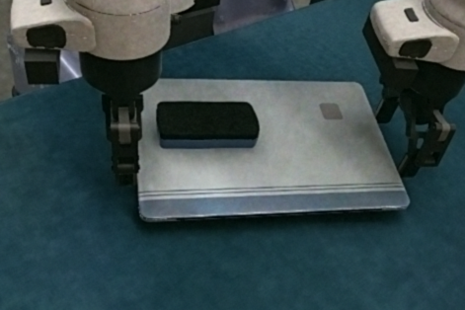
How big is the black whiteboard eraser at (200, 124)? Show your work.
Real size ≈ 11.5 cm
Edge pixels: (155, 124), (259, 124)
Apparent size = 259 − 155 = 104 px
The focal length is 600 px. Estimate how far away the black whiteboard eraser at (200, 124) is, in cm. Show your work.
Depth = focal length × real size ÷ apparent size = 600 × 11.5 ÷ 104 = 66.3 cm
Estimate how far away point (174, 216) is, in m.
0.608
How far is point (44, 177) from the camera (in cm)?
63.9
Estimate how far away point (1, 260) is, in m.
0.567
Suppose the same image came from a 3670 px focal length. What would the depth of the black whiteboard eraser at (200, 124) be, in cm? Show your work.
Depth = focal length × real size ÷ apparent size = 3670 × 11.5 ÷ 104 = 405.8 cm
